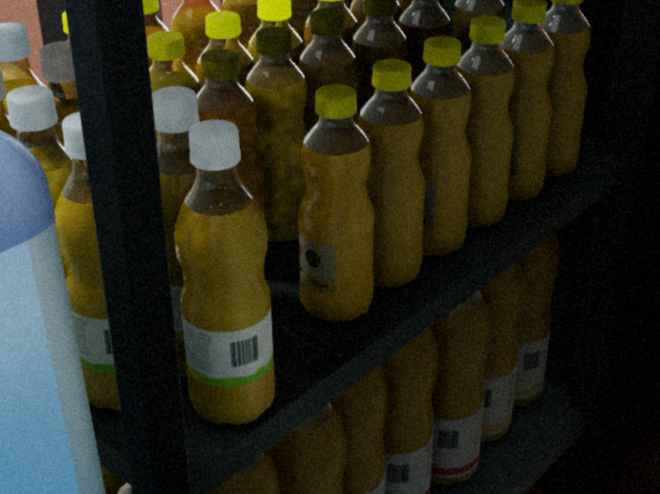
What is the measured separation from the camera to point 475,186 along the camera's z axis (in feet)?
3.19

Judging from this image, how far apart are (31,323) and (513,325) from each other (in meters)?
0.71

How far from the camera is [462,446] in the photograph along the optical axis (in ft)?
3.83

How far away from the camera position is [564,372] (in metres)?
1.37

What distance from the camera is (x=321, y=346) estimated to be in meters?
0.84

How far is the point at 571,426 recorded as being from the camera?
4.233 feet

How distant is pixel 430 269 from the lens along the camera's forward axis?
3.079 ft

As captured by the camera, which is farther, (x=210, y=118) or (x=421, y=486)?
(x=421, y=486)

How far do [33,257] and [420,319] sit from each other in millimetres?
408

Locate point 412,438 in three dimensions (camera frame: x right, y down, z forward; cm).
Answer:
(8.6, 20.0, 109.1)

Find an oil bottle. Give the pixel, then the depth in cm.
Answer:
(215, 217), 67.1 cm

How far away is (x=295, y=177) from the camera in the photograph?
94.6 centimetres

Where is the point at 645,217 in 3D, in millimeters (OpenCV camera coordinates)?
(377, -35, 1251)

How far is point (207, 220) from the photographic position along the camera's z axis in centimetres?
67.2

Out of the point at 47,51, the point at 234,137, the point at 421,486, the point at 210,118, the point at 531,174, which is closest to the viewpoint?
the point at 234,137

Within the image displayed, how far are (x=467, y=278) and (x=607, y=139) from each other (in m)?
0.30

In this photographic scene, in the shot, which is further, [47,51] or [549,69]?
[549,69]

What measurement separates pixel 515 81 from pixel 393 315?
0.27 m
